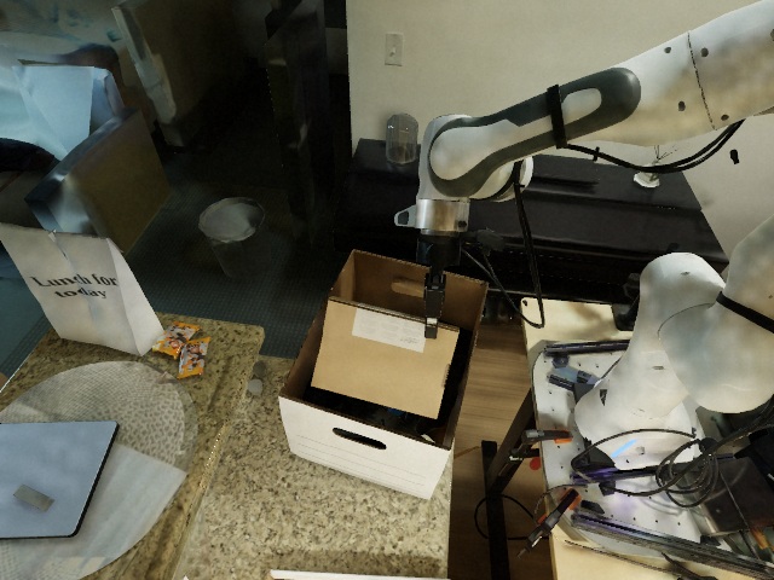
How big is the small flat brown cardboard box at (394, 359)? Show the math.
True span ≈ 22.8 cm
Edge pixels: (320, 341), (448, 373)
Apparent span = √((448 − 320)² + (373 − 341)²) = 132 px
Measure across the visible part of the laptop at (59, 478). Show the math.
True span ≈ 21.6 cm
Edge pixels: (59, 422), (59, 537)
Apparent span = 537 − 422 = 115 px
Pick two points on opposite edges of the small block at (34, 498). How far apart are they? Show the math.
True span ≈ 6.8 cm
Edge pixels: (16, 489), (50, 506)
Apparent span = √((50 − 16)² + (506 − 489)²) = 38 px
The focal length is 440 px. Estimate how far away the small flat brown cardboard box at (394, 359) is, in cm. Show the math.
Depth = focal length × true span / apparent span = 440 × 22.8 / 132 = 76.0 cm
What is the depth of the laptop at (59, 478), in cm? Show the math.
Depth = focal length × true span / apparent span = 440 × 21.6 / 115 = 82.6 cm
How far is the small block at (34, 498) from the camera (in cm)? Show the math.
Depth = focal length × true span / apparent span = 440 × 6.8 / 38 = 78.7 cm
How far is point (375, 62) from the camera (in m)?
1.735
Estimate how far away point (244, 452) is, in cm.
95.4
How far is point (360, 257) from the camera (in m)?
1.012
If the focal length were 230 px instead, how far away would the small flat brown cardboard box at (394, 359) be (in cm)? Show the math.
Depth = focal length × true span / apparent span = 230 × 22.8 / 132 = 39.7 cm
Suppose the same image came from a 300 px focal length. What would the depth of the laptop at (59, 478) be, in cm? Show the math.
Depth = focal length × true span / apparent span = 300 × 21.6 / 115 = 56.3 cm
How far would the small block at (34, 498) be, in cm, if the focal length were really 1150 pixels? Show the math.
Depth = focal length × true span / apparent span = 1150 × 6.8 / 38 = 205.8 cm
